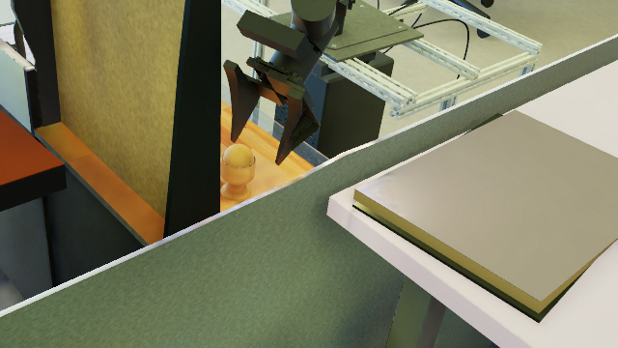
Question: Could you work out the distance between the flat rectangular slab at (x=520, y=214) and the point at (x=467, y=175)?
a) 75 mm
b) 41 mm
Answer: a) 75 mm

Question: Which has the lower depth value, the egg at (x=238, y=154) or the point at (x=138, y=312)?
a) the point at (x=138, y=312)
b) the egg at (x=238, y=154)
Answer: a) the point at (x=138, y=312)

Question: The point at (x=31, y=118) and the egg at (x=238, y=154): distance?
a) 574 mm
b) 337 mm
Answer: b) 337 mm

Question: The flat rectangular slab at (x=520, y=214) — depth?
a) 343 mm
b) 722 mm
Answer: b) 722 mm

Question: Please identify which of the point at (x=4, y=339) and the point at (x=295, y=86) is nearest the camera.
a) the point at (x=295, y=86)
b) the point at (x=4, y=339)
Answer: b) the point at (x=4, y=339)

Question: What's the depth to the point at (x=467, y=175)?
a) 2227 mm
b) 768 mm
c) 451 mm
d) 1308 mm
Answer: b) 768 mm

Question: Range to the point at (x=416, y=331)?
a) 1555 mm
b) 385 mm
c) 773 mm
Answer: c) 773 mm

